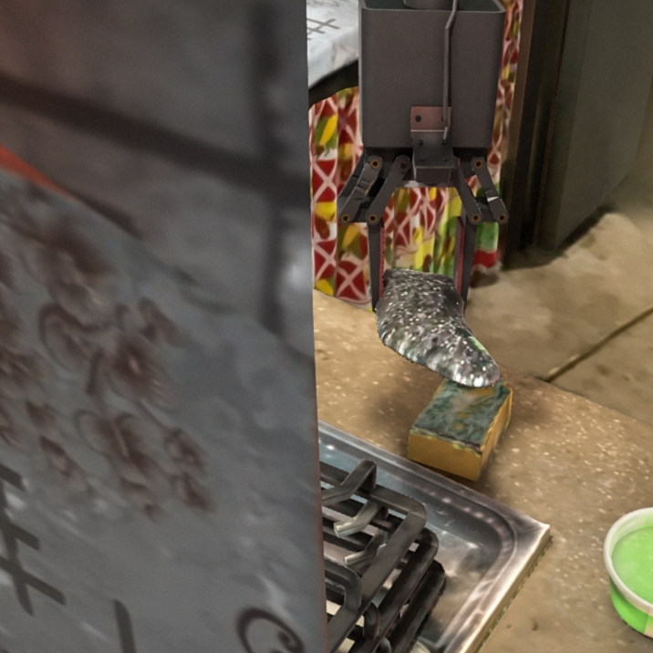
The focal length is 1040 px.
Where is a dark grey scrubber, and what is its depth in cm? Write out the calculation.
Location: (433, 304)
Edge pixels: (394, 351), (463, 315)
Size in pixels = sqrt((463 - 394)^2 + (351 - 315)^2) = 78 px
True size: about 6.0 cm
Distance from the camera = focal length * true size / size in pixels = 1040 * 6.0 / 78 = 80.0 cm
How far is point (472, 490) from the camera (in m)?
0.949
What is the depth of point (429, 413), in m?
0.994
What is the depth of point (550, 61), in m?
2.585
